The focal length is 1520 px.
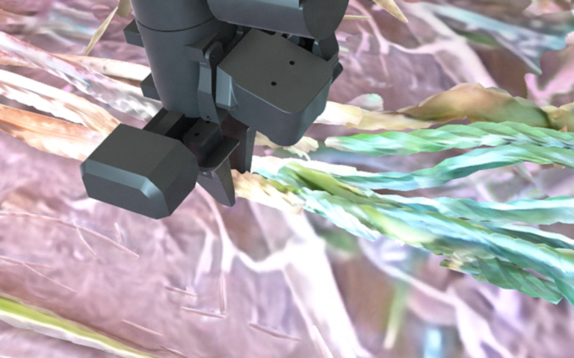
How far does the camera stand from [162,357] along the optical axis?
0.94 meters

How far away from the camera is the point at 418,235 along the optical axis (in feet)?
3.01

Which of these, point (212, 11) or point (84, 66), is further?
point (84, 66)

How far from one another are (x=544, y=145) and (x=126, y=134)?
0.919 ft

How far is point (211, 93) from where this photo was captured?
871 millimetres

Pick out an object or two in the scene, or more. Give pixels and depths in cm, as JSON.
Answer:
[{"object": "onion", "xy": [329, 194], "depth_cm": 94.0}, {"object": "loose green leaf", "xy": [49, 327], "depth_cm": 94.1}]

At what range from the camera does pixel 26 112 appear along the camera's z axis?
105.3 centimetres

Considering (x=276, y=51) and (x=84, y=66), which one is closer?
(x=276, y=51)

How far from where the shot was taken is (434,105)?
104.2 centimetres

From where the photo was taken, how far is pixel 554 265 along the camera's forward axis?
2.915 ft

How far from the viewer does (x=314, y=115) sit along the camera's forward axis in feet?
2.90

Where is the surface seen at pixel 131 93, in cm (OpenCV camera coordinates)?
(-10.9, -6.0, 106.3)

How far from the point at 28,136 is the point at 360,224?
266 millimetres

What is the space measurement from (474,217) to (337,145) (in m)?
0.10

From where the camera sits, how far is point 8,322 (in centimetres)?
94.3

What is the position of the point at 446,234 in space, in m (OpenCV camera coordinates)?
(0.096, 0.034, 0.914)

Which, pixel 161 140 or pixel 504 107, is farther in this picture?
pixel 504 107

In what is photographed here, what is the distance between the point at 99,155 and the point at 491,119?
0.980 ft
